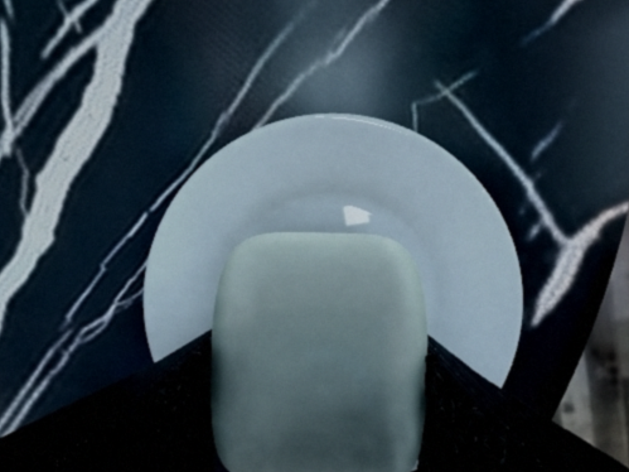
<question>the depth at the spot at pixel (144, 263) in inches? Answer in JSON.</question>
<answer>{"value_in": 4.8}</answer>
<question>Need depth of the spot at pixel (240, 160) from the camera. Measure in inches. Answer in JSON.</question>
<answer>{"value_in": 4.2}</answer>
<question>Identify the one closer to the camera: the spot at pixel (493, 232) or the spot at pixel (43, 162). Answer in JSON.</question>
<answer>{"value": "spot at pixel (493, 232)"}</answer>
<question>Depth to the spot at pixel (514, 206), please. Measure in inches. Answer in JSON.</question>
<answer>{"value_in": 4.5}</answer>
<question>If I'm looking through this camera, how far away is the spot at pixel (439, 176) in inches? Answer in JSON.</question>
<answer>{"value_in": 4.1}</answer>
